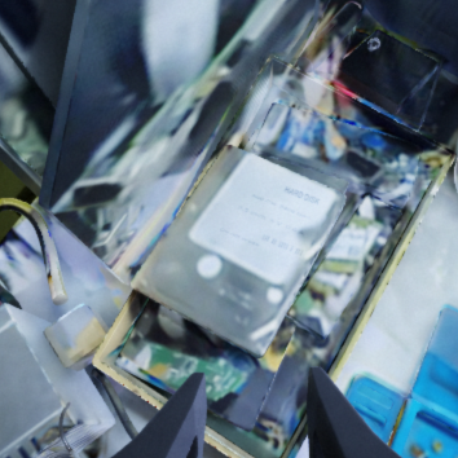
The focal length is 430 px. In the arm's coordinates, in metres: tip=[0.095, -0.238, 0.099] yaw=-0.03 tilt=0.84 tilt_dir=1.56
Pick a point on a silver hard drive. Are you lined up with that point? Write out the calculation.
Silver hard drive: pixel (241, 295)
Going straight down, the gripper lands at: (261, 401)
Gap right in the picture ≈ -0.010 m
Gap up in the picture ≈ 0.043 m
Picture right, in the arm's axes = (cos(yaw), sin(yaw)) = (cos(-0.03), sin(-0.03)) = (1.000, -0.030)
Picture up, in the arm's axes = (-sin(yaw), cos(yaw)) = (0.030, 1.000)
Move = gap right × picture right + gap up × picture up = -0.010 × (1.000, -0.030) + 0.043 × (0.030, 1.000) = (-0.009, 0.043) m
Goal = tip + move = (0.095, -0.238) + (-0.009, 0.043) = (0.086, -0.195) m
Length of the move = √((-0.009)² + 0.043²) = 0.044 m
Lined up (within 0.02 m)? 0.044 ≥ 0.02, so no
